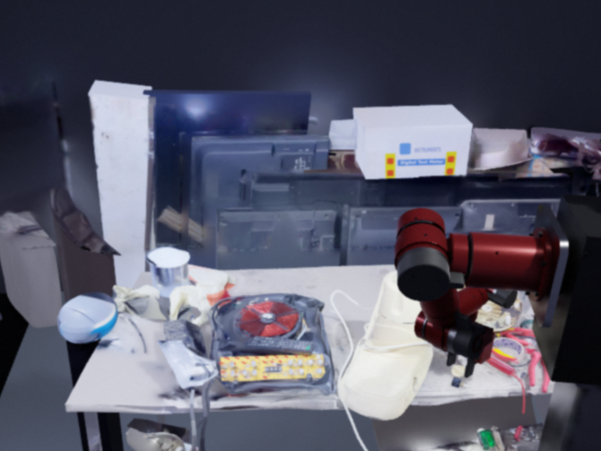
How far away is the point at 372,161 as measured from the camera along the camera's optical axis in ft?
10.57

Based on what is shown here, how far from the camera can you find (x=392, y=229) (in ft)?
10.72

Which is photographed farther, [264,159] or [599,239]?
[264,159]

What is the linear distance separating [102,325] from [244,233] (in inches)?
49.84

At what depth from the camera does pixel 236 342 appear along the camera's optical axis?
78.07 inches

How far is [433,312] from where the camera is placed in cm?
148.4

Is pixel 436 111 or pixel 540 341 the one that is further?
pixel 436 111

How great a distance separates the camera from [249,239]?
127.40 inches

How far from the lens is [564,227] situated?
132.5 centimetres

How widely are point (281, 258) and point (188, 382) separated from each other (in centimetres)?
154.3

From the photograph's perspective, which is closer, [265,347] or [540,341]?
[540,341]

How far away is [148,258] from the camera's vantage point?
7.085 feet

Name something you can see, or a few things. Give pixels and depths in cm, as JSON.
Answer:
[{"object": "yellow circuit board", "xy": [302, 363], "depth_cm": 187.1}, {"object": "dark brown box", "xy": [95, 256], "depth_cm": 332.1}, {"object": "white test meter box", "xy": [405, 136], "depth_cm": 320.6}]

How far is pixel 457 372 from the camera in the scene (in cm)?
193.0

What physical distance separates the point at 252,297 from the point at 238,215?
41.27 inches

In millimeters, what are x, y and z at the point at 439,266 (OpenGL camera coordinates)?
(253, -75, -1262)

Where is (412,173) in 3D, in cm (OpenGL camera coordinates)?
(52.7, 24.5, -328.4)

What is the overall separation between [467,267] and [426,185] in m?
2.05
